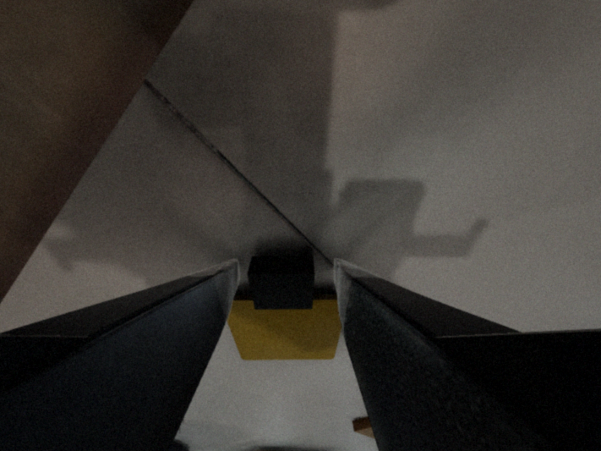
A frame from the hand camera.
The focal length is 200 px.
Estimate how far from the lens the yellow panel at [274, 325] is. No need to be exact.
0.10 meters
dist pixel [379, 439] to the yellow panel at [274, 325]? No need to be exact.
0.07 meters
Which of pixel [379, 439] or pixel [292, 255] is the shorter distance from the camera?
pixel [379, 439]
